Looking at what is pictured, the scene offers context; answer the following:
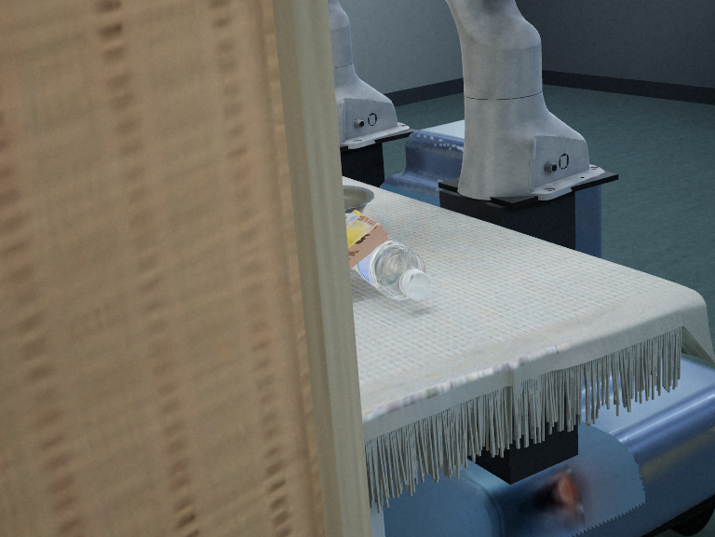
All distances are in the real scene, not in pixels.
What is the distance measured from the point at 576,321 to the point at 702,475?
2.984ft

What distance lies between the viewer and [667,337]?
42.01 inches

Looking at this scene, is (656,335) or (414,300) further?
(414,300)

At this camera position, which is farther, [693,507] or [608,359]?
[693,507]

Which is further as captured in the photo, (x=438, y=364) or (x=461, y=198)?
(x=461, y=198)

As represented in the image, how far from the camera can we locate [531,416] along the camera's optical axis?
999 millimetres

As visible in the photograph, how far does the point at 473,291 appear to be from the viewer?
3.776 feet

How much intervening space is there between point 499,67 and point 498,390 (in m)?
0.602

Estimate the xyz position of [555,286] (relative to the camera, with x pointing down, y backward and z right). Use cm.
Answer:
(2.0, -114.4, 21.5)

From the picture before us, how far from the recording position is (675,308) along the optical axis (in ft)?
3.491

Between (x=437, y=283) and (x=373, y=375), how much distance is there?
0.242 metres

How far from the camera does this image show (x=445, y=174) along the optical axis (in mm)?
1759

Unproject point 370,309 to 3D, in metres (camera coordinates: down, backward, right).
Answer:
(0.044, -1.123, 0.013)

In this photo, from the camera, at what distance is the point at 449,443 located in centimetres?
95.5

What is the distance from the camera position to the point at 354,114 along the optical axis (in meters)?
1.885

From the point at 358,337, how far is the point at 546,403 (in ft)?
0.643

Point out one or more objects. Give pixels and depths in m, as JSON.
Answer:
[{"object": "fringed tablecloth", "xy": [481, 353], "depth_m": 0.993}, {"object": "clear plastic bottle", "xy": [398, 257], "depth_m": 1.115}]

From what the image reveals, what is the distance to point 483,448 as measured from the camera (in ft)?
5.354
